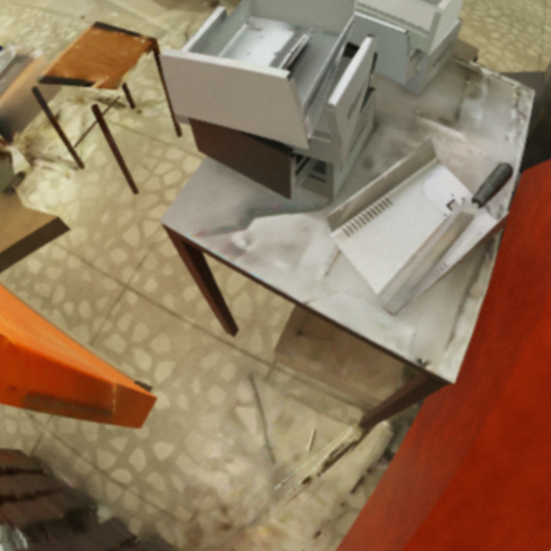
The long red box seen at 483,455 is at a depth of 56.1 cm.
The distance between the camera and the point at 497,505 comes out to 56.1 cm.
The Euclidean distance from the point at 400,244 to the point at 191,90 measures 40.1 cm.
